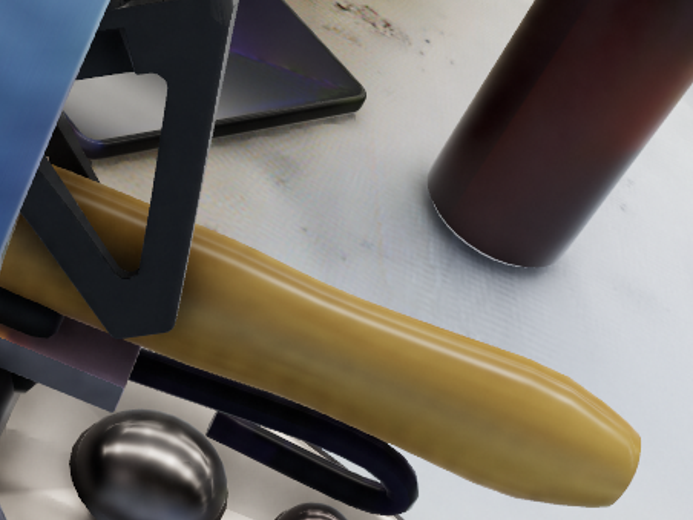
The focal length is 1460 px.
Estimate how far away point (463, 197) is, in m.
0.606
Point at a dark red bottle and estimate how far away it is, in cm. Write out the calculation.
Position in the image: (591, 60)
Edge pixels: (521, 21), (660, 126)
Size in pixels = √((660 - 521)² + (126 - 21)²) = 174 px
True size ≈ 6.8 cm
Distance from the camera = focal length · true size / size in pixels = 1460 · 6.8 / 174 = 57.1 cm
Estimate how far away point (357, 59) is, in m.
0.679
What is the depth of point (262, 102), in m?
0.608
